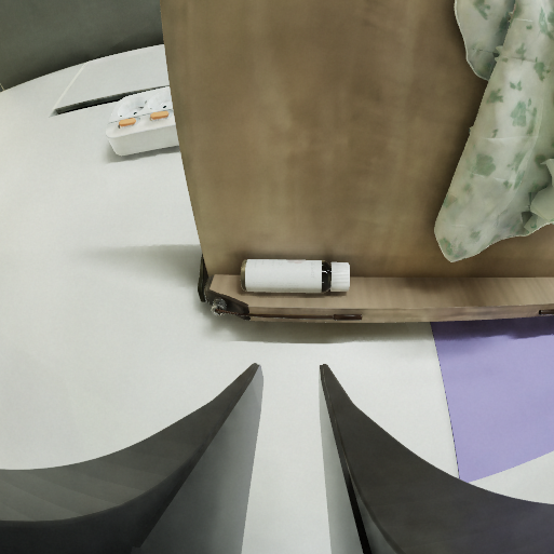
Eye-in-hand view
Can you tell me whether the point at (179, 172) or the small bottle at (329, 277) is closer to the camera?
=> small bottle at (329, 277)
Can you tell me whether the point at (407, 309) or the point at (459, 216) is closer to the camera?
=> point at (459, 216)
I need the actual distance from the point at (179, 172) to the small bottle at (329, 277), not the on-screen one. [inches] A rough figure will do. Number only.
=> 9
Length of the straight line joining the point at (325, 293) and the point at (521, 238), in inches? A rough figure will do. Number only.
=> 6
